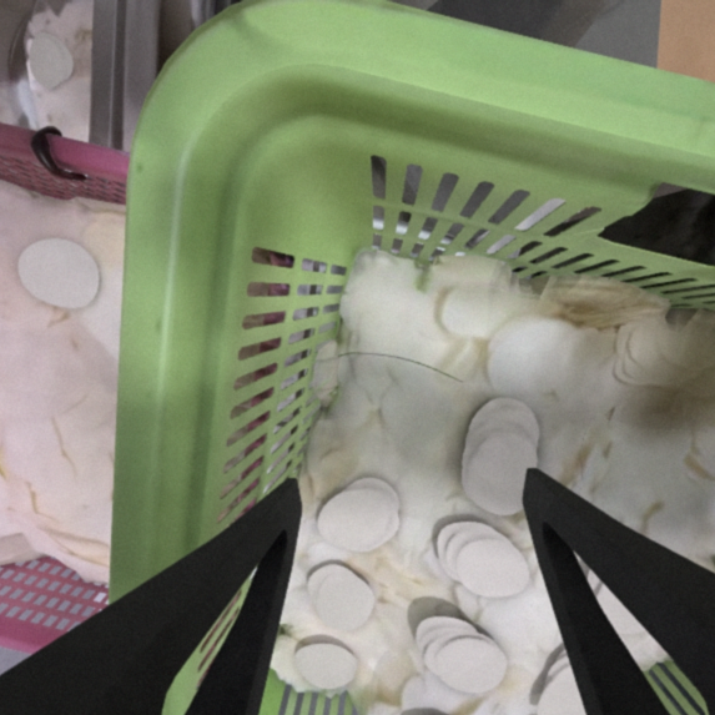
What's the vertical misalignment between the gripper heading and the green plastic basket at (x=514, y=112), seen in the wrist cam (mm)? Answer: 107 millimeters up.
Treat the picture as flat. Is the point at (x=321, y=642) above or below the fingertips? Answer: Below.
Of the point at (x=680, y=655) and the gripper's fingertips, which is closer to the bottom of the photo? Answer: The point at (x=680, y=655).
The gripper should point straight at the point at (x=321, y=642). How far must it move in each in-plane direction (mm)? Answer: 75 millimeters left / 321 millimeters down.
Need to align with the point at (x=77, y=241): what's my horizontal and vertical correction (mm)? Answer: 258 millimeters left / 56 millimeters up.
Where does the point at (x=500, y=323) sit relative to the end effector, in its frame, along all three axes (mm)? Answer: 72 millimeters right / 3 millimeters up / 161 millimeters forward.
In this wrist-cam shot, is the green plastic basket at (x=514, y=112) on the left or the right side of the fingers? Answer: Right.
